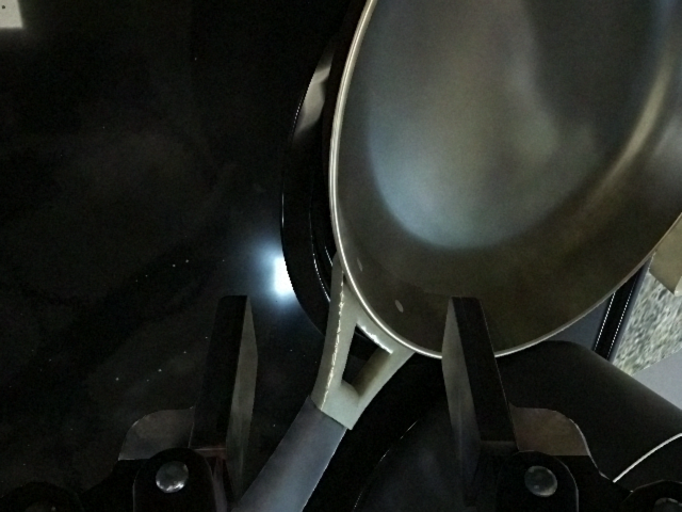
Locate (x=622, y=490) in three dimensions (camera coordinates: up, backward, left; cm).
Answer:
(-3.8, -9.8, -4.5)

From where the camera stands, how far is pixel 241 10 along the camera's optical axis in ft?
0.624

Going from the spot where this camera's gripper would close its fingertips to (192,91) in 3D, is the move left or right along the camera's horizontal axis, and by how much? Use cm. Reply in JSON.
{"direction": "left", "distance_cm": 4.9}

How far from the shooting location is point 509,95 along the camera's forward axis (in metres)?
0.246

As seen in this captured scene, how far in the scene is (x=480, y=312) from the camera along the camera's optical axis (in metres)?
0.125

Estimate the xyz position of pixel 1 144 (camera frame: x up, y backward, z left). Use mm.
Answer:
(31, -171, 95)

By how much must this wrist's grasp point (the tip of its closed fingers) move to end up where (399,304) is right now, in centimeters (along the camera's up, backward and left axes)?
(-0.5, -10.0, -2.0)

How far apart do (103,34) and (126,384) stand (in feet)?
0.418

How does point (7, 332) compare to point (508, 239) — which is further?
point (508, 239)

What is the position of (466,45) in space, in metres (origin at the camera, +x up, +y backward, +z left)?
(0.076, -0.221, -0.045)

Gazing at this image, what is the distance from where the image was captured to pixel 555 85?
0.256m

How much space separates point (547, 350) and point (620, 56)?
156 millimetres

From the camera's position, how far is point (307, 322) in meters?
0.271

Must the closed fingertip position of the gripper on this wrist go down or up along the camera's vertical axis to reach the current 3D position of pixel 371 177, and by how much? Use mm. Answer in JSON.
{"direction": "up", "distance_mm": 43}

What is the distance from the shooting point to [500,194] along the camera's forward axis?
27.1 centimetres

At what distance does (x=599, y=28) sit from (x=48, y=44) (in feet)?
0.682

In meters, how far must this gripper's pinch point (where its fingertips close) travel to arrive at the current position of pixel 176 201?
0.097

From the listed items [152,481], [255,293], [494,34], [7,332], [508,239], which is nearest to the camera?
[152,481]

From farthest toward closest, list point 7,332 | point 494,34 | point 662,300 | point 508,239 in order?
point 662,300 > point 508,239 > point 494,34 > point 7,332

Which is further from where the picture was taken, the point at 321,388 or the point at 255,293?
the point at 255,293

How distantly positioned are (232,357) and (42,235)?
0.348ft

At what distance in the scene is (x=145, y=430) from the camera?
10.6cm

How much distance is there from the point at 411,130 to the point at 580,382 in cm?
17.1

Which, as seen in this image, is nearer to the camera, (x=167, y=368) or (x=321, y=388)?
(x=321, y=388)

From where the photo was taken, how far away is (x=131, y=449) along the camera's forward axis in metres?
0.104

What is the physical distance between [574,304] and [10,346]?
0.777ft

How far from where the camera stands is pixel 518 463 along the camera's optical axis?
0.316 feet
